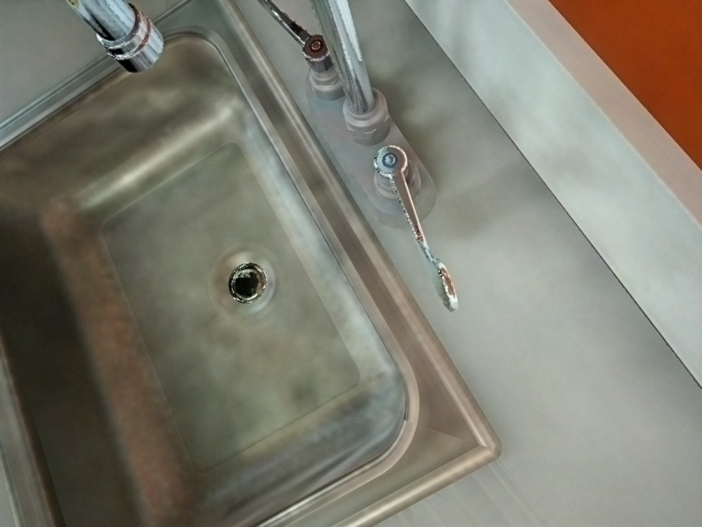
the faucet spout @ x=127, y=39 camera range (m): 0.17
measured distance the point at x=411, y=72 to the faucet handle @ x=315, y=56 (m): 0.09
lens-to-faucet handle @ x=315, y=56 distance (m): 0.29
